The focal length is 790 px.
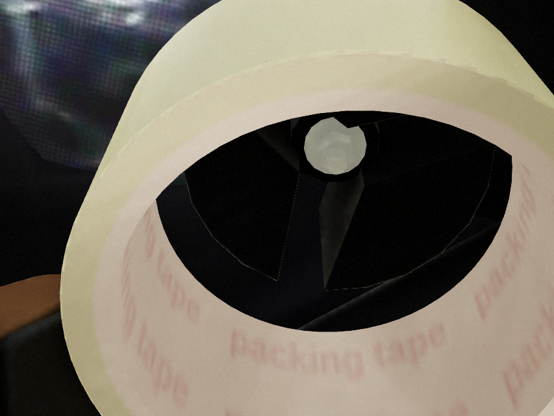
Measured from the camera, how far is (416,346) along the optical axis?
0.177m

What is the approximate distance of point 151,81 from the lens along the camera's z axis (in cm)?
13.6

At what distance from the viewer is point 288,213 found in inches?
7.45

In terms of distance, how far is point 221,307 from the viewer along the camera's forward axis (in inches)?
7.22

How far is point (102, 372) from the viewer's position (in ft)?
0.440

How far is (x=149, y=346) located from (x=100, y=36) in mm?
99

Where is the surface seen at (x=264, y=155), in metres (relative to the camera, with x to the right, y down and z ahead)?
(-0.003, -0.012, 0.181)

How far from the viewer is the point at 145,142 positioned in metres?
0.113

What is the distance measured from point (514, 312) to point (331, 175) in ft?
0.192

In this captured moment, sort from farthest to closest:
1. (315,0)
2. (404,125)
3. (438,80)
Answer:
(404,125)
(315,0)
(438,80)

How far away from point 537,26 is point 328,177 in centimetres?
7.1

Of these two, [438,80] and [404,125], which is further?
[404,125]

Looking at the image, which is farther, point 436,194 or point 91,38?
point 91,38

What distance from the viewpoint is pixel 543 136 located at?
11.2cm

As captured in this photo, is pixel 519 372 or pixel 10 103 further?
pixel 10 103

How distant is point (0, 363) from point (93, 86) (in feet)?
0.352

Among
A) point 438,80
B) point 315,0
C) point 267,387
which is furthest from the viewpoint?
point 267,387

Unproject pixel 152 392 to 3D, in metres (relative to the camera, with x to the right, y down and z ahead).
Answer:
(-0.022, 0.033, 0.142)

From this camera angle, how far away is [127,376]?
5.29 inches

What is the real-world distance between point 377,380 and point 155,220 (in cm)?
5.9

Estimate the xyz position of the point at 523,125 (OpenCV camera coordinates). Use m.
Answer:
(0.034, -0.012, 0.112)

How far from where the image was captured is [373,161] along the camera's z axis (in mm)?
195

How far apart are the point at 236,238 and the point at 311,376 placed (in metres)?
0.039
